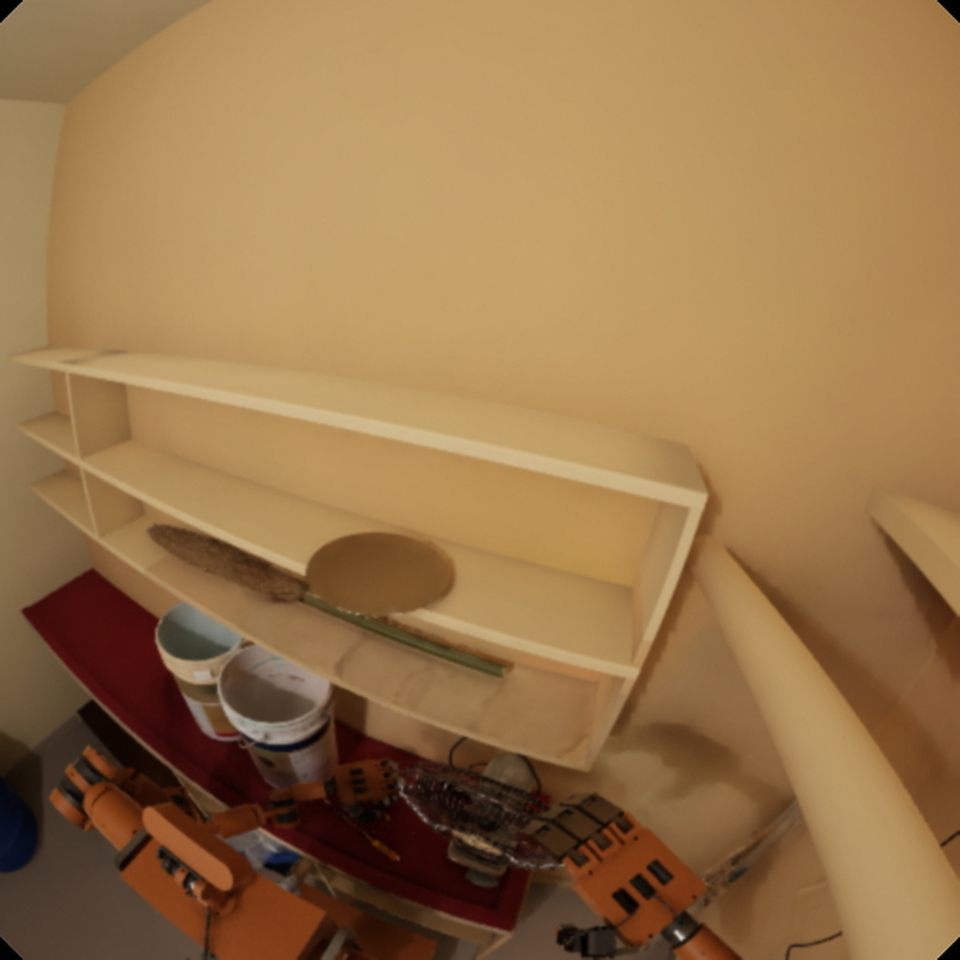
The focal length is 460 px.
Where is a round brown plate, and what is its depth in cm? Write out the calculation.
Position in the image: (417, 580)
Edge pixels: (306, 574), (449, 574)
Apparent span = 449 − 306 = 143 px
Actual span ≈ 25.4 cm
Depth = focal length × actual span / apparent span = 460 × 25.4 / 143 = 81.7 cm
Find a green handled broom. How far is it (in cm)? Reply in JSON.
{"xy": [197, 544], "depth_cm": 112.8}
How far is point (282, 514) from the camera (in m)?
0.936
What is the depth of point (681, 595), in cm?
81.1
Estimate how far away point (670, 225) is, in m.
0.602
